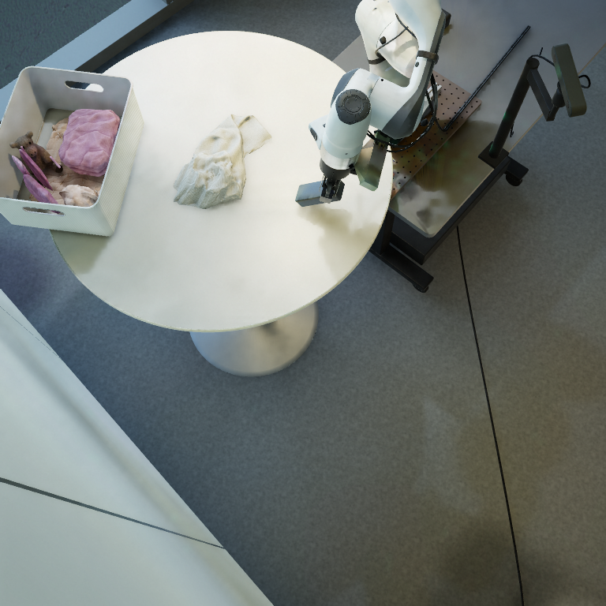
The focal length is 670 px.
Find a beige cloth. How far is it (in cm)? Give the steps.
Position in the image: (218, 184)
Opposite edges: (195, 149), (245, 175)
Span in the image = sqrt((245 - 195)^2 + (175 - 149)^2) = 56 px
Physical span ≈ 15.5 cm
Distance from the camera = focal length * physical span / span in the image = 670 * 15.5 / 56 = 185.4 cm
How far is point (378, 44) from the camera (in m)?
1.694
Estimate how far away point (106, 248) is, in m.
1.689
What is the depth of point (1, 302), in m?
2.353
